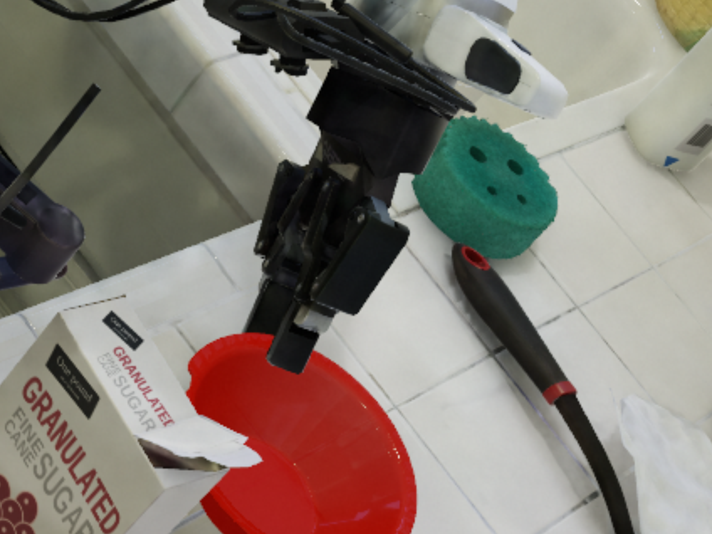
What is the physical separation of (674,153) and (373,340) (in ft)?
1.353

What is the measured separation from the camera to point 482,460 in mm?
1273

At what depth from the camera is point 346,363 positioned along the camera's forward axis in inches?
49.48

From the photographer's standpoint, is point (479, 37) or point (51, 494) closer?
point (51, 494)

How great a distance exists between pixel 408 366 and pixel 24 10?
0.403 m

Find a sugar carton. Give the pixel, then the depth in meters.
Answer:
(42, 482), 0.931 meters

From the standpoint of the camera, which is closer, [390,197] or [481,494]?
[390,197]

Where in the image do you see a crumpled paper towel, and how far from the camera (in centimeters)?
(674, 482), 134.1 centimeters

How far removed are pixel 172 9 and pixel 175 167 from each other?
0.365 feet

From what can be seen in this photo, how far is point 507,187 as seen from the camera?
4.598 feet

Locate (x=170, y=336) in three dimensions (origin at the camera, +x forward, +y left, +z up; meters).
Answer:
(1.185, 0.105, -0.039)

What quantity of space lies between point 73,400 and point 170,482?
0.063 m

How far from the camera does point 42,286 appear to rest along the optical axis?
1517 millimetres

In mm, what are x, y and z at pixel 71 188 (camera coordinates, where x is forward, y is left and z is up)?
(1486, 202, 55)

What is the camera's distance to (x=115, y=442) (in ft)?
2.934

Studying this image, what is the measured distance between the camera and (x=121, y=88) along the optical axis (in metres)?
1.433

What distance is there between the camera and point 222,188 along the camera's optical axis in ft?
4.608

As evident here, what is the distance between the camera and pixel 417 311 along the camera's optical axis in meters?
1.327

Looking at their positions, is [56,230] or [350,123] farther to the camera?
[350,123]

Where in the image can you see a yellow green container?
(689, 17)
